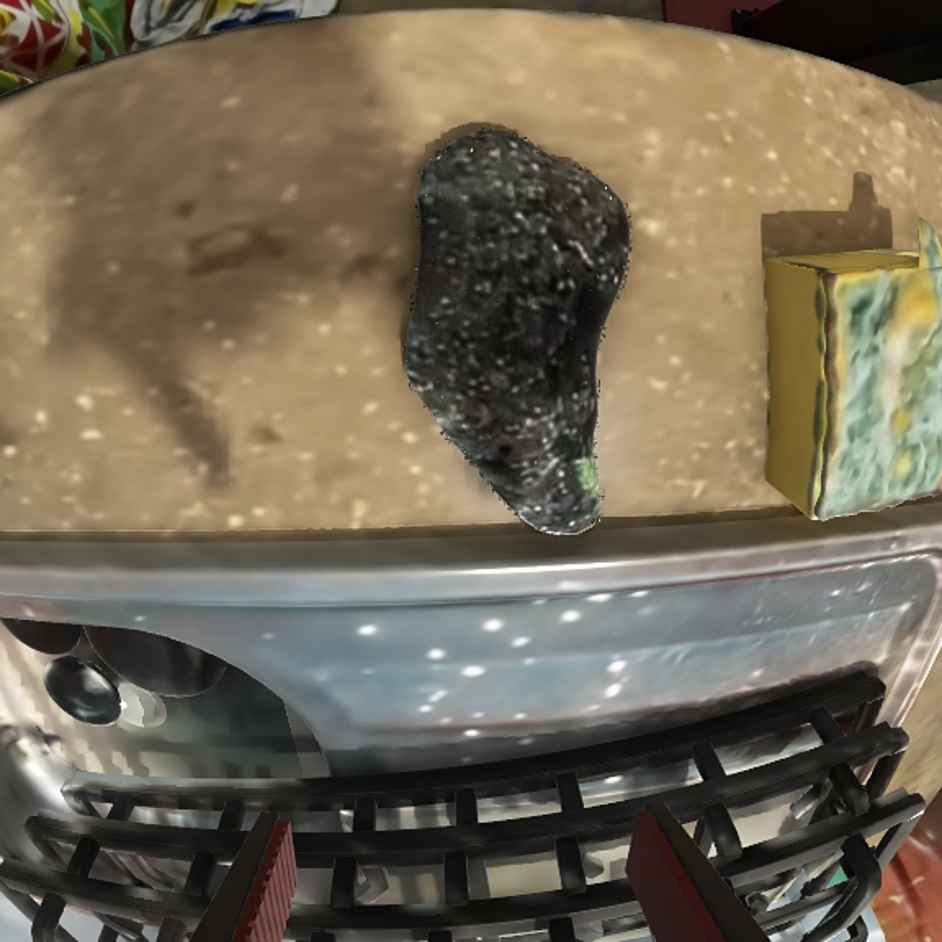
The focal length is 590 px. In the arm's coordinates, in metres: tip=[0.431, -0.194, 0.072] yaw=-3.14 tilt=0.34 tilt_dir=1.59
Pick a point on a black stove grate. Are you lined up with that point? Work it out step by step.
Black stove grate: at (309, 790)
Spot straight below the gripper: (449, 602)
Offset right in the image ≈ -0.068 m
Offset up in the image ≈ -0.117 m
Image right, in the arm's axes = (cos(yaw), sin(yaw)) = (cos(-3.14), sin(-3.14)) = (-1.000, -0.002)
Image up, in the arm's axes = (-sin(yaw), cos(yaw)) = (0.002, -1.000)
Move = offset right · image right + offset up · image up = -0.068 · (-1.000, -0.002) + (-0.117) · (0.002, -1.000) = (0.068, 0.117) m
Goal = tip + move = (0.431, -0.194) + (0.068, 0.117) = (0.499, -0.077) m
Length of the move = √(0.068² + 0.117²) = 0.135 m
Lined up (within 0.02 m)? 0.135 ≥ 0.02, so no
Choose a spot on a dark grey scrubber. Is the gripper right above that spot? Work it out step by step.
Dark grey scrubber: at (512, 352)
Spot straight below the gripper: (449, 602)
Offset right in the image ≈ 0.017 m
Offset up in the image ≈ 0.102 m
Image right, in the arm's axes = (cos(yaw), sin(yaw)) = (cos(-3.14), sin(-3.14)) = (-1.000, -0.002)
Image up, in the arm's axes = (-sin(yaw), cos(yaw)) = (0.002, -1.000)
Move = offset right · image right + offset up · image up = 0.017 · (-1.000, -0.002) + 0.102 · (0.002, -1.000) = (-0.017, -0.102) m
Goal = tip + move = (0.431, -0.194) + (-0.017, -0.102) = (0.414, -0.296) m
Length of the move = √((-0.017)² + (-0.102)²) = 0.103 m
Lined up (within 0.02 m)? 0.103 ≥ 0.02, so no
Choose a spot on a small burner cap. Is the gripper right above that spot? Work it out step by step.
Small burner cap: at (82, 682)
Spot straight below the gripper: (449, 602)
Offset right in the image ≈ -0.267 m
Offset up in the image ≈ -0.155 m
Image right, in the arm's axes = (cos(yaw), sin(yaw)) = (cos(-3.14), sin(-3.14)) = (-1.000, -0.002)
Image up, in the arm's axes = (-sin(yaw), cos(yaw)) = (0.002, -1.000)
Move = offset right · image right + offset up · image up = -0.267 · (-1.000, -0.002) + (-0.155) · (0.002, -1.000) = (0.267, 0.156) m
Goal = tip + move = (0.431, -0.194) + (0.267, 0.156) = (0.698, -0.038) m
Length of the move = √(0.267² + 0.156²) = 0.309 m
Lined up (within 0.02 m)? 0.309 ≥ 0.02, so no
